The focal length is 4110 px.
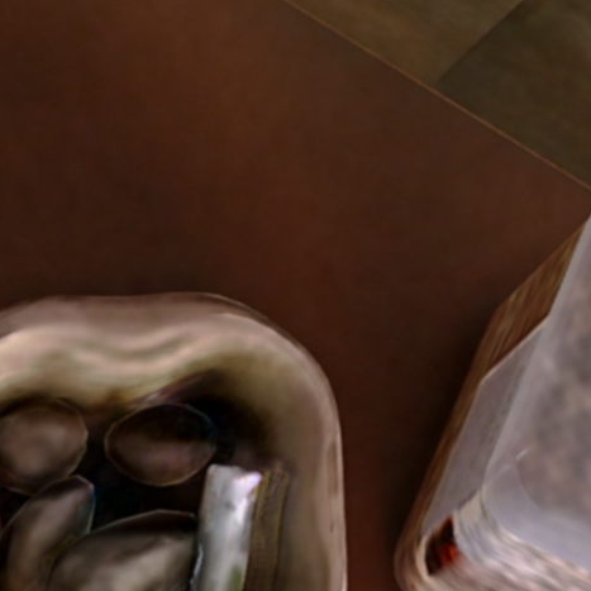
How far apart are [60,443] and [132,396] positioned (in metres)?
0.02

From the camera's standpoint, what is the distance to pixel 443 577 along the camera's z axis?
3.481ft

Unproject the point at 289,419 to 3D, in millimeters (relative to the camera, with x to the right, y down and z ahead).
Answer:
(-2, 32, 1068)

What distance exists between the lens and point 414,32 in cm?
121.4

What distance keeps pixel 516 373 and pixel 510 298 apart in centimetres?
7.4

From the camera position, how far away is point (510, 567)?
102.7cm

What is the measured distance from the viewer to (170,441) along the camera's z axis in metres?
1.07

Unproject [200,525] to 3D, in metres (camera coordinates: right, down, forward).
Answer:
(-0.024, 0.059, 1.055)

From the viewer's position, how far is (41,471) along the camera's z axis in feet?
3.46

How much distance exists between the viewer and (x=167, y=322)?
1052 millimetres

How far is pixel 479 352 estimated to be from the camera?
3.641ft

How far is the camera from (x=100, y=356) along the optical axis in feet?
3.44

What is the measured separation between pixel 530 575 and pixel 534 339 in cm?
5.9
